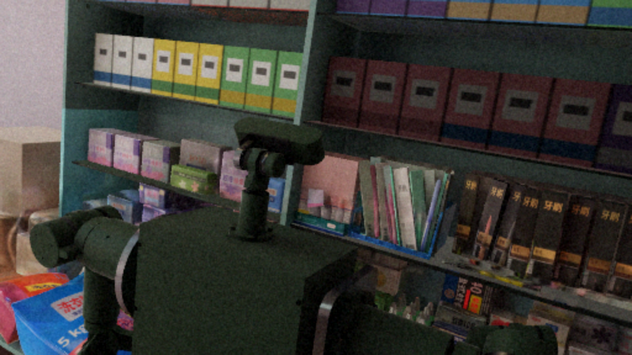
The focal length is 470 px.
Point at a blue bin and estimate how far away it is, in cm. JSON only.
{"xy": [415, 223], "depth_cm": 122.8}
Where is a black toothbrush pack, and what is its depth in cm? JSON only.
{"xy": [525, 207], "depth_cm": 112.6}
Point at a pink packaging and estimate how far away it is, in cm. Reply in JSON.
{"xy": [340, 180], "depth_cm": 129.9}
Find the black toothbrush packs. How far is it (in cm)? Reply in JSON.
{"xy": [489, 191], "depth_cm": 119.0}
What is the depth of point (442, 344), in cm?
59.7
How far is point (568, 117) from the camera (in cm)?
105.4
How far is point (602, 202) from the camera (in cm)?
106.0
